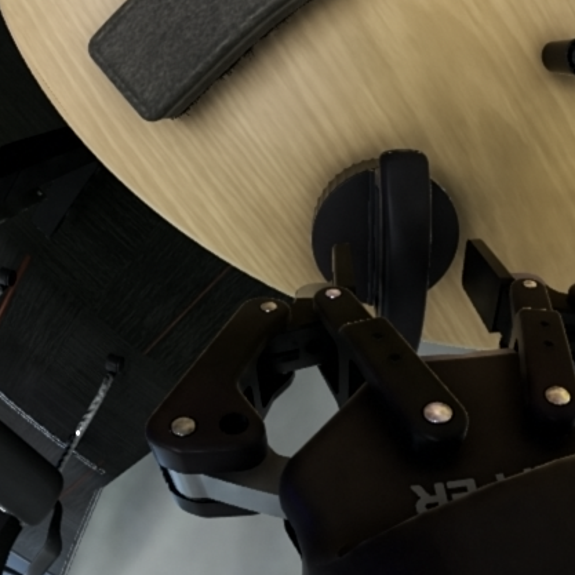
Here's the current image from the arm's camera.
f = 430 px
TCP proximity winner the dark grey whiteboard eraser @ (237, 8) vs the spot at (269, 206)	The spot at (269, 206)
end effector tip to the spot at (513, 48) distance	4.5 in
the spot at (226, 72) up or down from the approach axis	Up
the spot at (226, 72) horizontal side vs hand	Left
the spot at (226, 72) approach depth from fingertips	1.6 in
